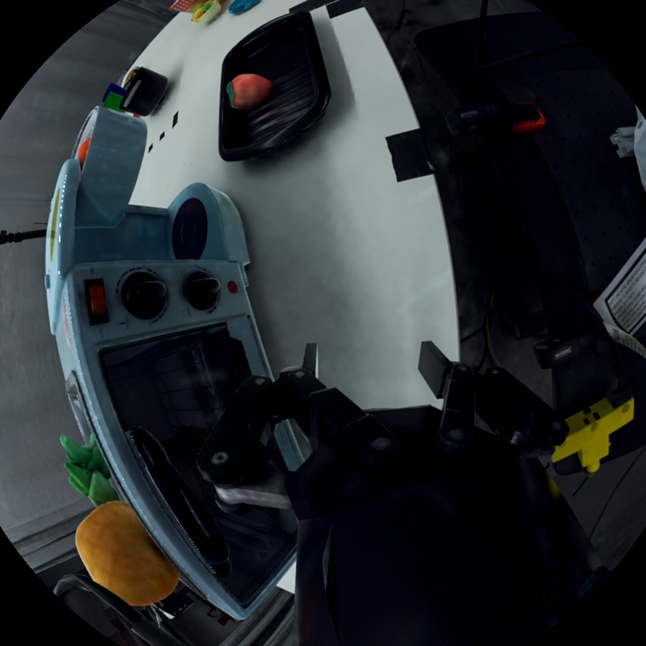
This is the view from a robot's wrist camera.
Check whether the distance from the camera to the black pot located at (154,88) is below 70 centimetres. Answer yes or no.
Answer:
yes
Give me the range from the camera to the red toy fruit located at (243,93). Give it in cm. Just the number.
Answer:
21.2
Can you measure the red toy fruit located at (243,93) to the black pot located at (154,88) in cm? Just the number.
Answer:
35.3
